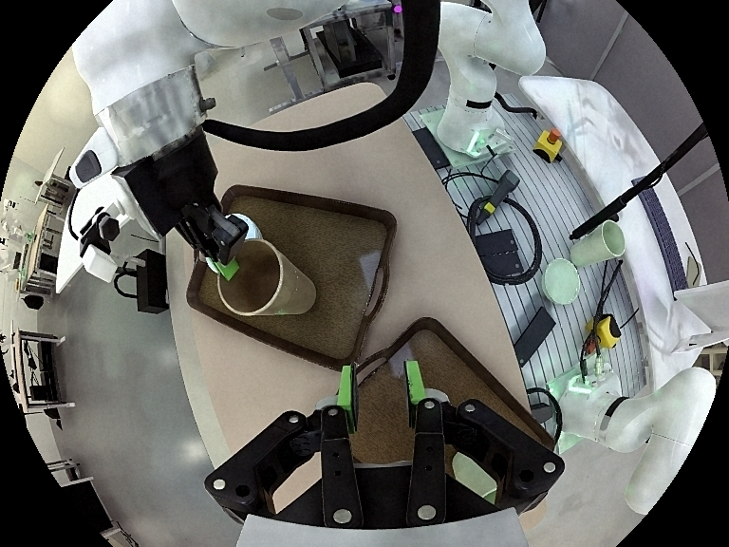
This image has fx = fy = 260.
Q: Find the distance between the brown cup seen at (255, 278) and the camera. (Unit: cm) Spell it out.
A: Thirty-four centimetres
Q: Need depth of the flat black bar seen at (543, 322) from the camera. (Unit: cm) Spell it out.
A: Fifty-one centimetres
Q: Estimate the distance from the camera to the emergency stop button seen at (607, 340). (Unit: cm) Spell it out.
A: Forty-one centimetres
